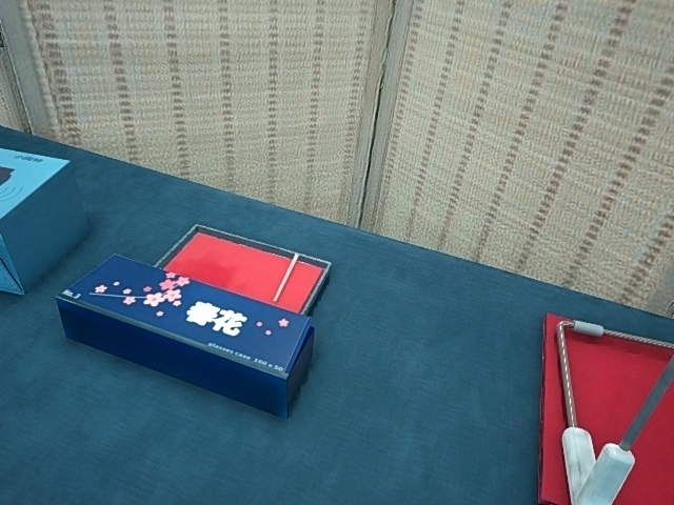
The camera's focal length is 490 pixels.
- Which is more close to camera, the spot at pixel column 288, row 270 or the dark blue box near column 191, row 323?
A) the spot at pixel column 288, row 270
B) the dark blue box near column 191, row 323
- B
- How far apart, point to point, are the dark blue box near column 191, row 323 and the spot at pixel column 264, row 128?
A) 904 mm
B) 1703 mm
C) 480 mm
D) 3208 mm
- C
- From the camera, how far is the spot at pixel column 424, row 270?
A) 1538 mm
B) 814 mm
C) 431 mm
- C
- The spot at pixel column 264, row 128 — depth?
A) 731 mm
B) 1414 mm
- A
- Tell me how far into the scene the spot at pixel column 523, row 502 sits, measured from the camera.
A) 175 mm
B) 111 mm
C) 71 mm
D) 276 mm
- D
